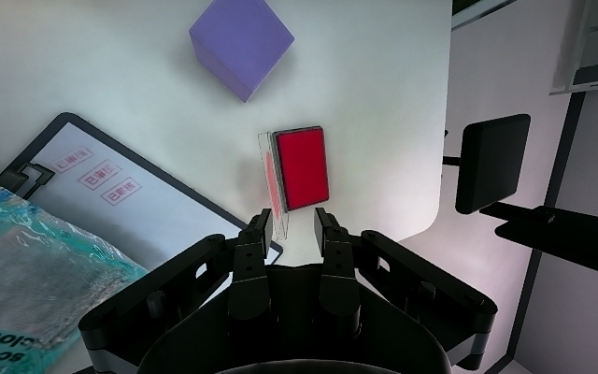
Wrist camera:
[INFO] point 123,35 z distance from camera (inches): 7.7
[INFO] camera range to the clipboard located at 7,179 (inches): 7.1
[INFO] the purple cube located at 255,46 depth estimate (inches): 7.1
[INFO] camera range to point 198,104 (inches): 9.1
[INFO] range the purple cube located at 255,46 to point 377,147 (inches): 9.9
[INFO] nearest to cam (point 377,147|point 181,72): point 181,72
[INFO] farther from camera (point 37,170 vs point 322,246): point 37,170
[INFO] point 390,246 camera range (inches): 3.8
